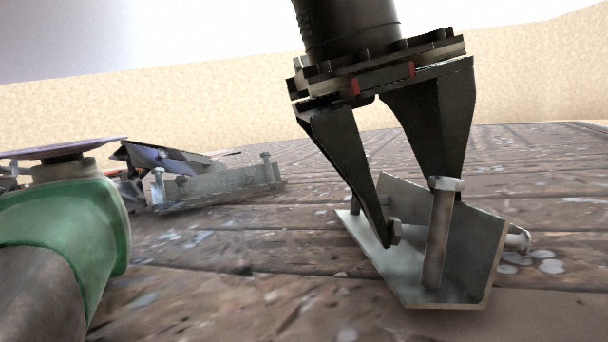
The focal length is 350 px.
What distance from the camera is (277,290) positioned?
204 mm

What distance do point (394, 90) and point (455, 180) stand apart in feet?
0.319

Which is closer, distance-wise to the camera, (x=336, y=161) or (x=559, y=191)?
(x=336, y=161)

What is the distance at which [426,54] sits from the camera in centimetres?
17.1

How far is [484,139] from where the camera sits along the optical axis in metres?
0.653

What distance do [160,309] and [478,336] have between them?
0.165m

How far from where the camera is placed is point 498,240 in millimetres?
142

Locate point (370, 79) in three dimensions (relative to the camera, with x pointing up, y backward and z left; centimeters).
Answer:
(4.4, -16.6, -3.1)

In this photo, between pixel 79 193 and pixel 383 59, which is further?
pixel 79 193

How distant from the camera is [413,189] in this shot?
0.230 m

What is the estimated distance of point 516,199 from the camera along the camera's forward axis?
298mm

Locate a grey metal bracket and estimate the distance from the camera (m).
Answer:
(176, 194), 0.439 m

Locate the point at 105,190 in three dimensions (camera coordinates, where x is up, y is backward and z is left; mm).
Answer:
(-12, -216, 123)

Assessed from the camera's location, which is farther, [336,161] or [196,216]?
[196,216]

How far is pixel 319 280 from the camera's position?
207 millimetres

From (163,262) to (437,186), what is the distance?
0.214 m

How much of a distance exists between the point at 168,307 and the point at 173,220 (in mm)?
200

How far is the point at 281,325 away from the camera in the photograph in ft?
0.557
